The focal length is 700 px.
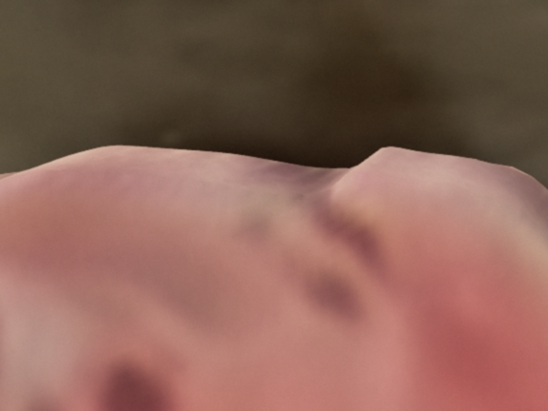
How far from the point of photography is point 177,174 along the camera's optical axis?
2.88 inches

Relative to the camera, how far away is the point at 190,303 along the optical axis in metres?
0.07

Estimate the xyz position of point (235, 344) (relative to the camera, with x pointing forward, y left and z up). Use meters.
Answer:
(0.067, 0.004, -0.013)

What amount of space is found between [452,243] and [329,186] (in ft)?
0.05

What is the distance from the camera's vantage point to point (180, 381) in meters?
0.07

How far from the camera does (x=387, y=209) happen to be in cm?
6.7

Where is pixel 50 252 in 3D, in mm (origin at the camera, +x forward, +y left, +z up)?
(68, 21, -5)

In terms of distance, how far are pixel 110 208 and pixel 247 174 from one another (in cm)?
1.5

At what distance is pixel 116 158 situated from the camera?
0.08 meters

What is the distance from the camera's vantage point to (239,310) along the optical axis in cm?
6.7

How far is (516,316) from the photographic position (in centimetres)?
6.3

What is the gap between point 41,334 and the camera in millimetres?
68

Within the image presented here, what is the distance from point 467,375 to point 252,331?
2.0cm

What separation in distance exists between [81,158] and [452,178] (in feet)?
0.13

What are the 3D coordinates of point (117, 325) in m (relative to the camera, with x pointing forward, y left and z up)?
(0.068, 0.015, -0.012)

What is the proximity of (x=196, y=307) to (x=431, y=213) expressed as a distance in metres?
0.02

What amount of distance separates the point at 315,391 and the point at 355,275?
11 millimetres

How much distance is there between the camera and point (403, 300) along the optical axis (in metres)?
0.06
